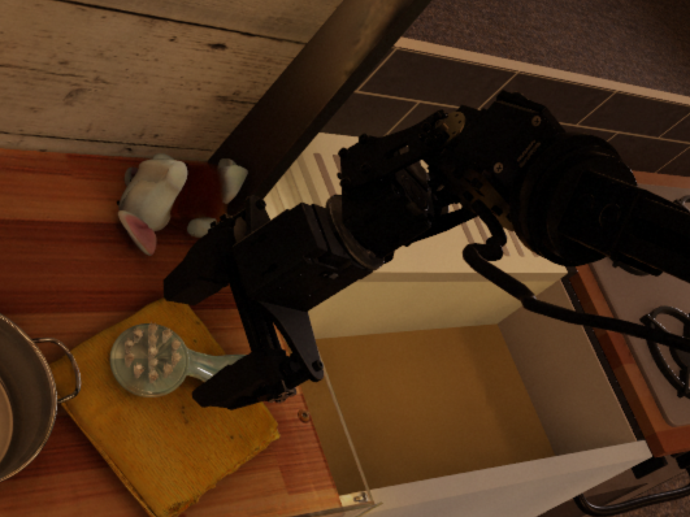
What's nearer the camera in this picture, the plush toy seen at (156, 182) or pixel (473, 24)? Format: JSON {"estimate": "plush toy seen at (156, 182)"}
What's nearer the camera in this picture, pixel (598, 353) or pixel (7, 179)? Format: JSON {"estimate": "pixel (7, 179)"}
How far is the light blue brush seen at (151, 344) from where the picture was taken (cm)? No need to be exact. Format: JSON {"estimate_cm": 54}
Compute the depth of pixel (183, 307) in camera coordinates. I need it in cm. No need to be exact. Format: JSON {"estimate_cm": 60}
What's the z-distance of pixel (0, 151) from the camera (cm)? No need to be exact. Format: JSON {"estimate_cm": 59}
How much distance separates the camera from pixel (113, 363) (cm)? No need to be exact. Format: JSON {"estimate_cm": 54}
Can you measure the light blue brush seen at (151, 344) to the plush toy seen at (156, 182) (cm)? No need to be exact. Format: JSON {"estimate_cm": 11}
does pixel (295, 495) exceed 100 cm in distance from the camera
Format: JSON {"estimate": false}
